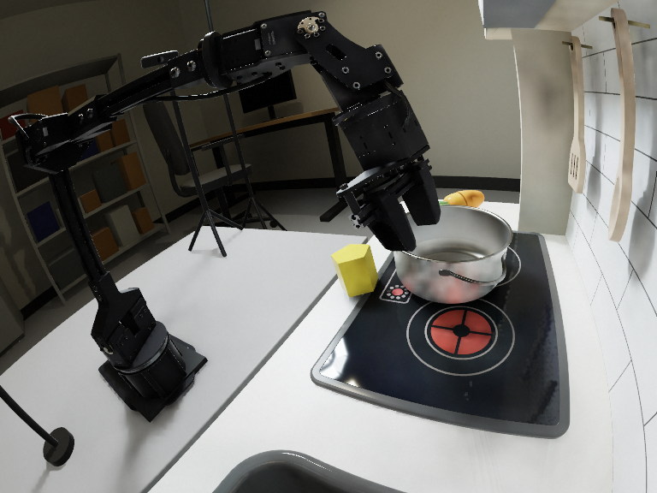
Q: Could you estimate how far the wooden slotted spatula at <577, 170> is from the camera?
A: 199 millimetres
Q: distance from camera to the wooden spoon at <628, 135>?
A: 93 millimetres
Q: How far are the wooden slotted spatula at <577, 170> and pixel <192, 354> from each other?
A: 548 millimetres
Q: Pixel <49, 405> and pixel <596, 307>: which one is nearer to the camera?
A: Pixel <596, 307>
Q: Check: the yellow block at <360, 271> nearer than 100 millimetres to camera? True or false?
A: False
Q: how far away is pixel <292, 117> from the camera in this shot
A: 1604 millimetres
